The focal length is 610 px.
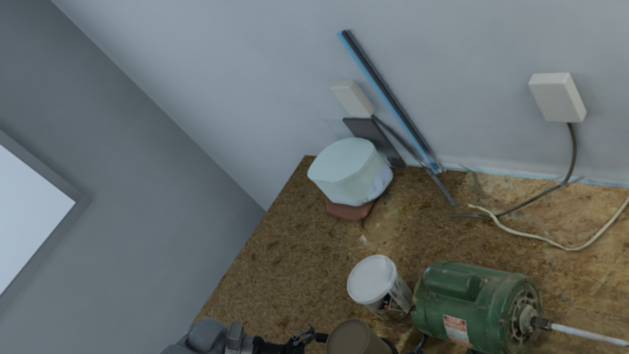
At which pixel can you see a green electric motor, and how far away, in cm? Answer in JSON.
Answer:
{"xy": [446, 303], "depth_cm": 120.5}

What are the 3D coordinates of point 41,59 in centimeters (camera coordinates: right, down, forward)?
(-101.0, -43.3, 224.2)

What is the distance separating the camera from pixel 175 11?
1784mm

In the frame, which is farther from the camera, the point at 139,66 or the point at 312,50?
the point at 139,66

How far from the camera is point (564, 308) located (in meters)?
1.234

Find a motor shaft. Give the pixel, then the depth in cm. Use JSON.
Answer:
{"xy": [537, 322], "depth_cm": 113.4}

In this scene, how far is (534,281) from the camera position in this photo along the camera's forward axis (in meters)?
1.194

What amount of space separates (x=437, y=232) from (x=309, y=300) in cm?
39.9

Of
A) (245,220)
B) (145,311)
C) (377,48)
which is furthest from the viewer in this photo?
(245,220)

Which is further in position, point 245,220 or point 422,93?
point 245,220

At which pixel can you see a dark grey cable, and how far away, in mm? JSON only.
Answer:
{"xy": [568, 177], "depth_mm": 1342}

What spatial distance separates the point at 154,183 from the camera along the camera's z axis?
258.8 centimetres

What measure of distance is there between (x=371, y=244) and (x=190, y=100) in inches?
40.04

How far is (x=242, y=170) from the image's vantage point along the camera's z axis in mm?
2664

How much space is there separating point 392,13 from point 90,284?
1.767 metres

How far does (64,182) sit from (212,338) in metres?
1.291

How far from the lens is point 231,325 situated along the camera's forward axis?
1.273 meters

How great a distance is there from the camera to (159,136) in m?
2.582

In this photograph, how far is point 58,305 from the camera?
93.27 inches

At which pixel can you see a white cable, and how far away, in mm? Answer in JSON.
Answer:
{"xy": [502, 227], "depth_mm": 1423}

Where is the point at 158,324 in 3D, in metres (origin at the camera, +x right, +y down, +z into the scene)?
(-0.685, 0.647, 2.665)
